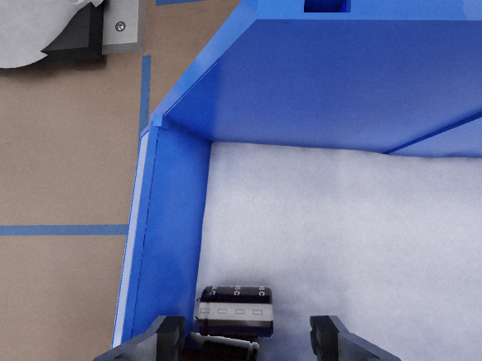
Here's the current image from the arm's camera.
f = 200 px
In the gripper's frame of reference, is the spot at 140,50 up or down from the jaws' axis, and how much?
9.2 in up.
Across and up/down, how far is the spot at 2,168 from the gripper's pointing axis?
10.5 in to the left, 4.2 in up.
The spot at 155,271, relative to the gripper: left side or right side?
Left.
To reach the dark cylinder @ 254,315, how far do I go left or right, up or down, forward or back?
0.2 in to the right, 0.1 in up, 0.2 in forward.
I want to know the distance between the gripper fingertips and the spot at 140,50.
10.7 in.
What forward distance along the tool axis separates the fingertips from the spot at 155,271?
0.4 in.
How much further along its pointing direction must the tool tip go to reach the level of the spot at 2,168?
3.6 in.
